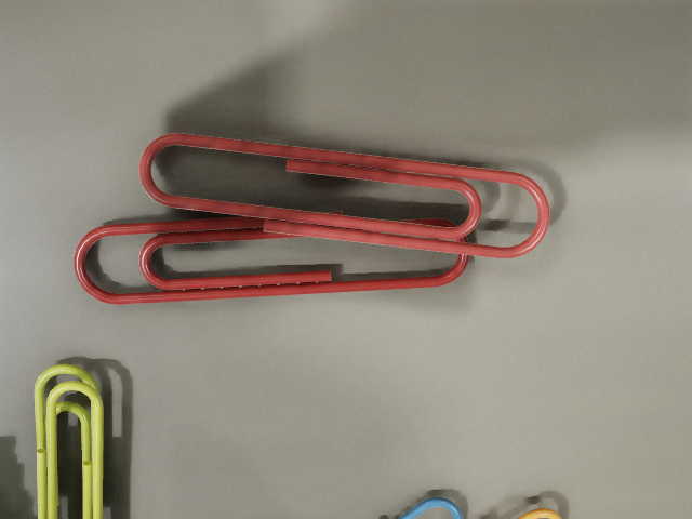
In this picture, how far from the camera is the spot at (x=517, y=75)? Tell me briefly. Looks like 3.9 inches.
What depth would a depth sensor at the camera report for the red paper clip near (x=167, y=282)? Answer in a sentence. It's 4.1 inches away.
Tell me how far into the scene the yellow-green paper clip near (x=44, y=501) sits, measured from the camera. Tell me briefly. 4.3 inches, roughly.
How far is the spot at (x=557, y=420) from where the picture was taken? Answer in a sentence. The depth is 4.4 inches.
Give an estimate of the distance between the spot at (x=610, y=417) and the red paper clip near (x=167, y=282). Tell me briefly. Looks like 2.4 inches.
